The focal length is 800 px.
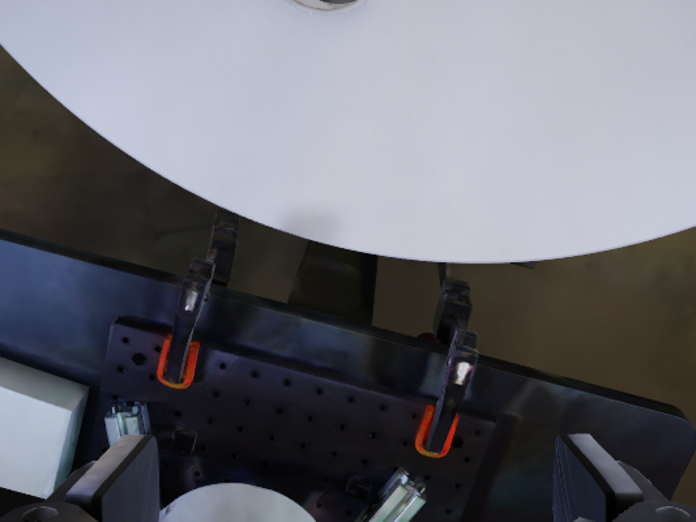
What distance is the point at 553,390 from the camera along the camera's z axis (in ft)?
2.03

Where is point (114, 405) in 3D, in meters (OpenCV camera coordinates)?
(-0.182, 0.112, 0.627)

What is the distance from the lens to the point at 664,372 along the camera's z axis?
1447mm

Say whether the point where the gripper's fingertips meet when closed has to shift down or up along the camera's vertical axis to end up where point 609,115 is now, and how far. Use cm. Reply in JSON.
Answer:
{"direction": "up", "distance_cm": 15.1}

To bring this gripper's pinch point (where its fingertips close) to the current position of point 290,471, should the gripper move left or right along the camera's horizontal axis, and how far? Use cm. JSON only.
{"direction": "left", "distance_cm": 4.8}

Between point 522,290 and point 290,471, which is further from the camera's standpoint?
point 522,290

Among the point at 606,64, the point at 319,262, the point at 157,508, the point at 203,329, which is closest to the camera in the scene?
the point at 157,508

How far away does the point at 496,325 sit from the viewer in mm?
1440

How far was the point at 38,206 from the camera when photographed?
1.43 meters

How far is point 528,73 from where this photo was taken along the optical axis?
0.58m

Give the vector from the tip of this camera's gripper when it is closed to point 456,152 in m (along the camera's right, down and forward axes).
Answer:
(0.079, -0.127, 0.417)

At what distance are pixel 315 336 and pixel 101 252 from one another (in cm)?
93.4

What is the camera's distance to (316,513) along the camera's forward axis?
0.66 metres

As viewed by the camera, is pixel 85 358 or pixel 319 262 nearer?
pixel 85 358

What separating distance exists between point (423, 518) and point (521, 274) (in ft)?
2.66

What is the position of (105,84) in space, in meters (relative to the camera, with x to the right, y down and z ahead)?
(-0.182, -0.133, 0.604)

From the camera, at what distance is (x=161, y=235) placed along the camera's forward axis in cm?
142.9

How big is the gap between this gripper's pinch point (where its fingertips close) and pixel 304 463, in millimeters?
473

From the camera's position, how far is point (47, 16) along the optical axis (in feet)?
1.94

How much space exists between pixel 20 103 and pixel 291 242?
515mm

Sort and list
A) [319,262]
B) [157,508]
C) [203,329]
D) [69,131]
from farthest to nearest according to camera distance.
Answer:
[69,131] > [319,262] > [203,329] > [157,508]

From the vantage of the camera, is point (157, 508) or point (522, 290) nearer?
point (157, 508)

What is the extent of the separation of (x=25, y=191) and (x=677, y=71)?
116.7 cm

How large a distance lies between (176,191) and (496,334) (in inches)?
24.48

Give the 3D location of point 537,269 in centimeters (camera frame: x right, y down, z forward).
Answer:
(33.0, 1.5, 139.9)

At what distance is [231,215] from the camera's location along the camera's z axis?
66.3 cm

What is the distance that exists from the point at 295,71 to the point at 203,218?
85.2 centimetres
